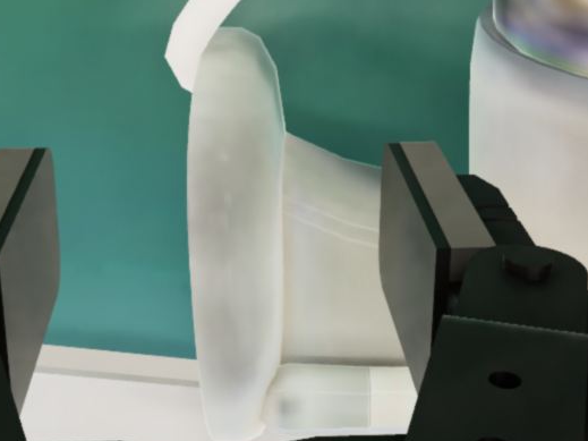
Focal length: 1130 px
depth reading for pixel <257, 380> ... 19.5 centimetres
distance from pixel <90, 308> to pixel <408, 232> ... 13.4 centimetres
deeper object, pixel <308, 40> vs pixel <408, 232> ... Pixel <308, 40>
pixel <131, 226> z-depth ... 25.1 centimetres
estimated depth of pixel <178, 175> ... 24.7 centimetres
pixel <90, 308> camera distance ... 25.7 centimetres
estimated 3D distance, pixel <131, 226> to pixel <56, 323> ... 3.0 centimetres
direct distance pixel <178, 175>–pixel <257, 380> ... 6.7 centimetres
